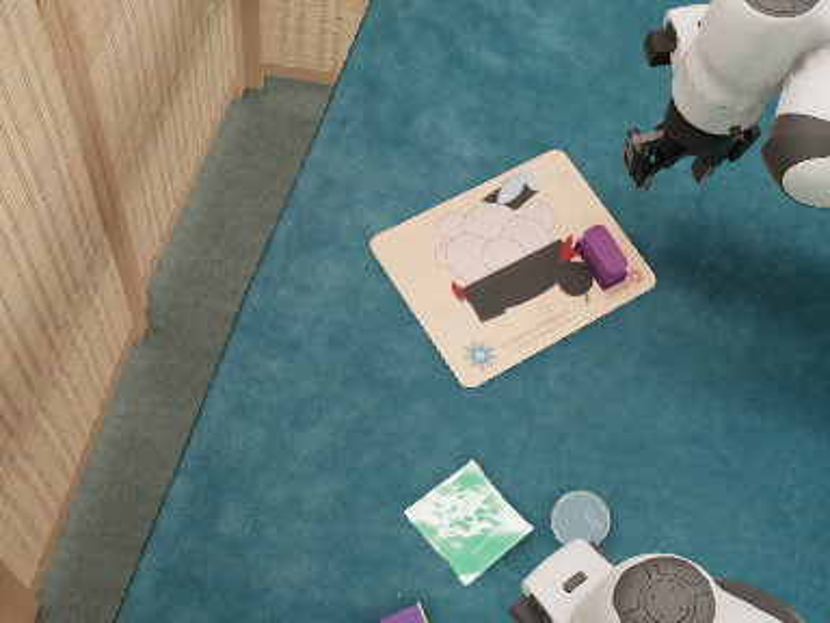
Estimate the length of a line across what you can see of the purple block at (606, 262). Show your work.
Actual size ≈ 6.8 cm
Opposite edges: (585, 231), (620, 282)
Size in pixels = √((620 - 585)² + (282 - 231)²) = 62 px
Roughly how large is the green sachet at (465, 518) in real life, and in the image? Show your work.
Actual size ≈ 9.4 cm
Opposite edges: (438, 486), (499, 557)
Size in pixels = √((499 - 438)² + (557 - 486)²) = 94 px
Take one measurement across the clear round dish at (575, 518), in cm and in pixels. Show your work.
Actual size ≈ 6.0 cm
Opposite edges: (551, 518), (608, 518)
Size in pixels = 608 - 551 = 57 px
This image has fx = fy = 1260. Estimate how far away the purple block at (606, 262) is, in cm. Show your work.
Distance from the camera = focal length · actual size / size in pixels = 1260 · 6.8 / 62 = 138.2 cm
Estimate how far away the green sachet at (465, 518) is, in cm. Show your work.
Distance from the camera = focal length · actual size / size in pixels = 1260 · 9.4 / 94 = 126.0 cm
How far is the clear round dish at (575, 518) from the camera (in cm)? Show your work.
Distance from the camera = focal length · actual size / size in pixels = 1260 · 6.0 / 57 = 132.6 cm
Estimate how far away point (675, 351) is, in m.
1.393
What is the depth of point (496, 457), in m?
1.310
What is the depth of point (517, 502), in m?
1.295
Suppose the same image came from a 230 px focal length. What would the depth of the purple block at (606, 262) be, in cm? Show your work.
Distance from the camera = focal length · actual size / size in pixels = 230 · 6.8 / 62 = 25.2 cm
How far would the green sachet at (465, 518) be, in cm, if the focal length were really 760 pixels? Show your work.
Distance from the camera = focal length · actual size / size in pixels = 760 · 9.4 / 94 = 76.0 cm
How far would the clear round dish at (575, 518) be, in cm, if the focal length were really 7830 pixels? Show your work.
Distance from the camera = focal length · actual size / size in pixels = 7830 · 6.0 / 57 = 824.2 cm
